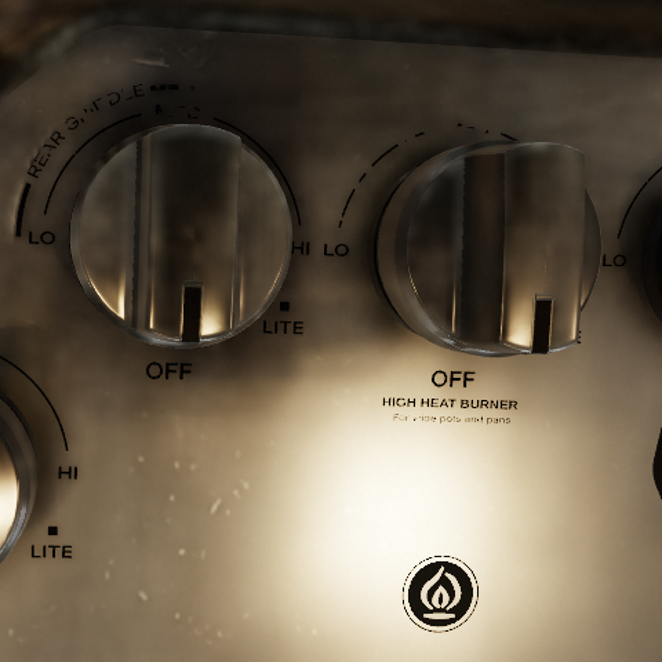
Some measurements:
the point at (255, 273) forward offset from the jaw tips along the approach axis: 7 centimetres
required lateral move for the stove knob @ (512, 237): right
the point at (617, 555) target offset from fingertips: right: 8 centimetres, down: 8 centimetres, forward: 8 centimetres
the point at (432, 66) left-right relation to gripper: right
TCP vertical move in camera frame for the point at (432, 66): up
